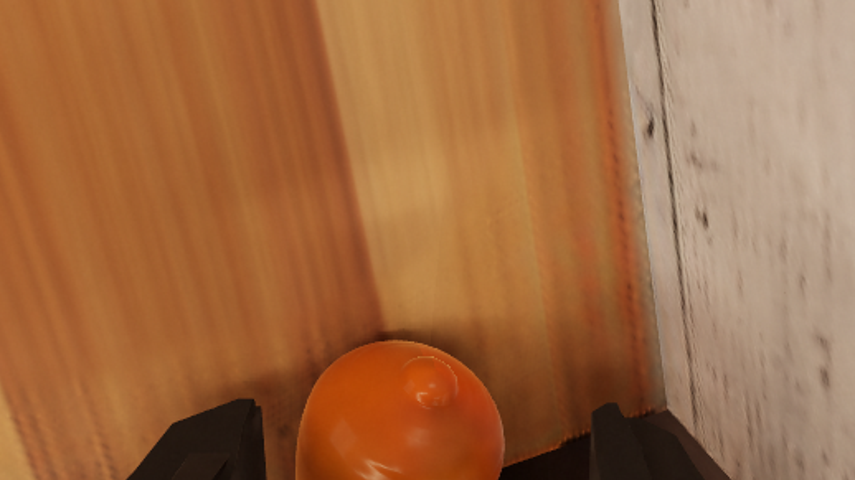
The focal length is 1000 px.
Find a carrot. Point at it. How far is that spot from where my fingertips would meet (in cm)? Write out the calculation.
Where the fingertips would meet: at (424, 464), depth ≈ 15.5 cm
Carrot: at (378, 475), depth ≈ 14.3 cm
Forward = object depth - fingertip depth = 14.3 - 15.5 = -1.2 cm
Right of the fingertips ≈ -0.6 cm
Down from the fingertips ≈ -0.2 cm
Total distance = sqrt(forward^2 + right^2 + down^2) = sqrt((-1.2)^2 + (-0.6)^2 + (-0.2)^2) = 1.4 cm
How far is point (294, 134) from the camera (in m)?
0.156
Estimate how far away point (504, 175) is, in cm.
17.0
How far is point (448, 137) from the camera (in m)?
0.165
